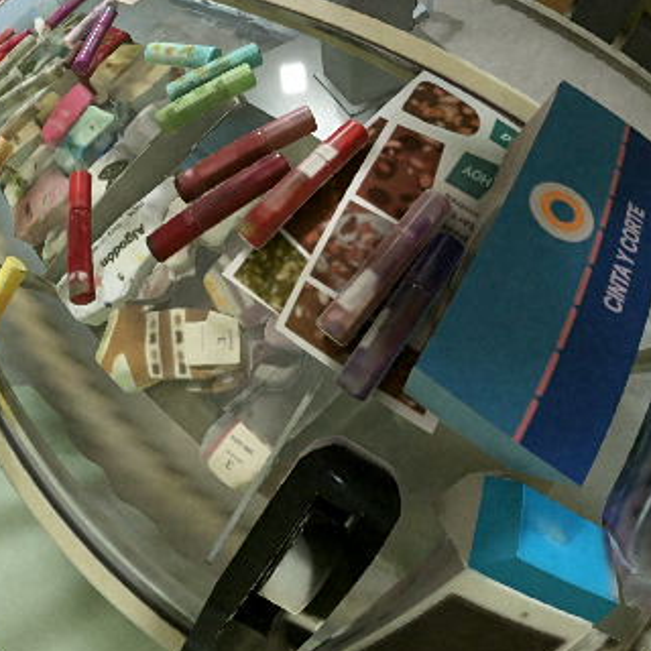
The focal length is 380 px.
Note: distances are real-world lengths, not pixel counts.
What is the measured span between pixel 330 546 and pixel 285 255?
0.438ft

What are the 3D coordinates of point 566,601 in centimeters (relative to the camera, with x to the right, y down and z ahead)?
(8.7, 11.7, 10.3)

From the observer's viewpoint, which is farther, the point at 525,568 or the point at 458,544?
the point at 458,544

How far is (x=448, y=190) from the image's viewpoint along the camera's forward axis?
185mm

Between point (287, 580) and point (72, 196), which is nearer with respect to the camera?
point (287, 580)

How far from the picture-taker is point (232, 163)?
188mm

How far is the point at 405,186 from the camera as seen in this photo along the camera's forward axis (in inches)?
7.36

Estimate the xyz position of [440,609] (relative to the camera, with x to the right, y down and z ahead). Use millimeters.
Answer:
(36, 109, 112)

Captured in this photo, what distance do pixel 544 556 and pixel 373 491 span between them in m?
0.071

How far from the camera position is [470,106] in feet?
0.635

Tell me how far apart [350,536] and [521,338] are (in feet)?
0.317

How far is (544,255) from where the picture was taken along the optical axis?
0.107m

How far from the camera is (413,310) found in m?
0.161

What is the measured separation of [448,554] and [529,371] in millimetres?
92

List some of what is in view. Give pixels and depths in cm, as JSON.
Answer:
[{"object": "blue carton", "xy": [517, 395], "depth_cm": 10.0}, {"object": "wine gloss tube", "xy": [208, 208], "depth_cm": 18.2}, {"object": "black tape dispenser", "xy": [271, 609], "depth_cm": 15.3}, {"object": "green lip balm", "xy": [180, 110], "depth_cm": 19.7}, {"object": "photo leaflets", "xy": [289, 253], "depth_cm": 18.8}, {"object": "red gloss tube", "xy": [273, 204], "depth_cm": 17.6}]

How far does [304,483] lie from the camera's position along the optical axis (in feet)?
0.456

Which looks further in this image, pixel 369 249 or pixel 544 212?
pixel 369 249

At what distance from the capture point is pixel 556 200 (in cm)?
10.9
